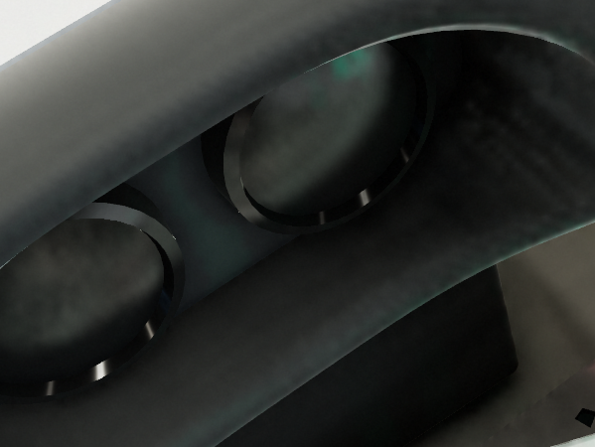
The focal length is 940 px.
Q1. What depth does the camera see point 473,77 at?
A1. Around 218 millimeters

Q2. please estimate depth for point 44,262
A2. Around 185 millimeters

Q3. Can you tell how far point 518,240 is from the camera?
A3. Around 209 millimeters

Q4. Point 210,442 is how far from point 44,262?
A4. Around 56 millimeters

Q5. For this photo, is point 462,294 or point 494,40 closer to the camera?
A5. Point 494,40

